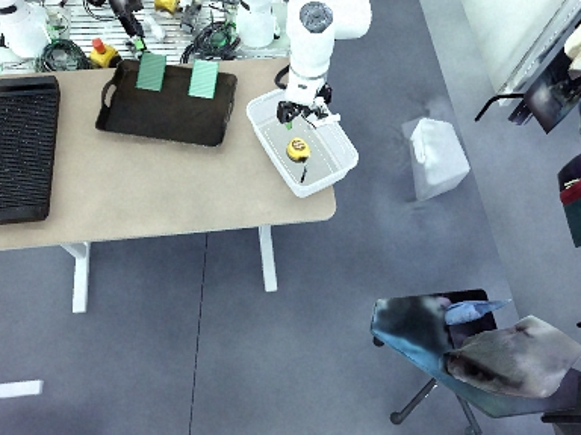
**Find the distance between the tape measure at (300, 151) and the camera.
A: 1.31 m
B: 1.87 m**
A

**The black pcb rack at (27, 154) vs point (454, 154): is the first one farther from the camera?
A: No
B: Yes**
A

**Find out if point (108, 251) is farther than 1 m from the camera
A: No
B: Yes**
B

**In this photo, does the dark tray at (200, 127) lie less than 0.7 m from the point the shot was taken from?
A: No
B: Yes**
A

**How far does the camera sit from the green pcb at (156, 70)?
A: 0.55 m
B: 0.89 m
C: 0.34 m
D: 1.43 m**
D

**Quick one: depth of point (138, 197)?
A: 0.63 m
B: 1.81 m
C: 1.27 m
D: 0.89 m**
C

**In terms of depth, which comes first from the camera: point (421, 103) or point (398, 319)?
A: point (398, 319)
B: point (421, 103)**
A

